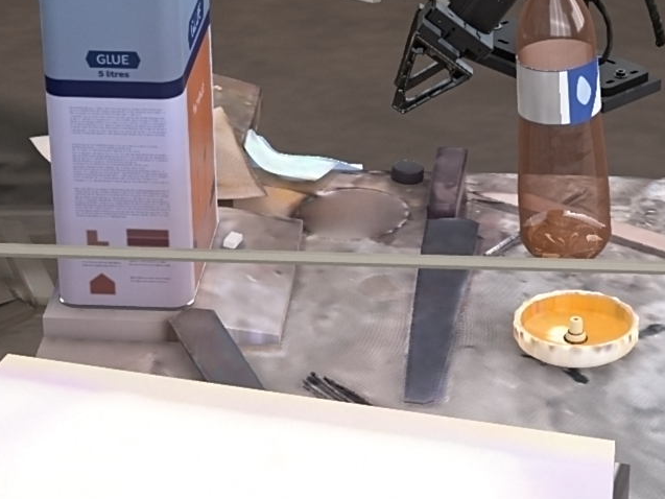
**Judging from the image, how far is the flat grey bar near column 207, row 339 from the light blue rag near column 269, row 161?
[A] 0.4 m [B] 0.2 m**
A

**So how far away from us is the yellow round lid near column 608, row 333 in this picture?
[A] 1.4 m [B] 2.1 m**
B

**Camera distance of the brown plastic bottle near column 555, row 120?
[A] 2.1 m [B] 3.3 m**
A

